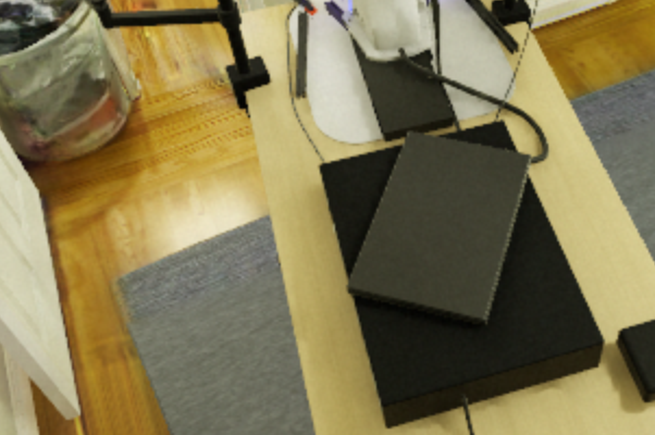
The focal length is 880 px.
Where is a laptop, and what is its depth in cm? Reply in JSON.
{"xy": [434, 214], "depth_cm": 148.9}
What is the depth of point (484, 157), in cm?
156.4
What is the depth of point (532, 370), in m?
1.35
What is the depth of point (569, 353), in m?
1.35
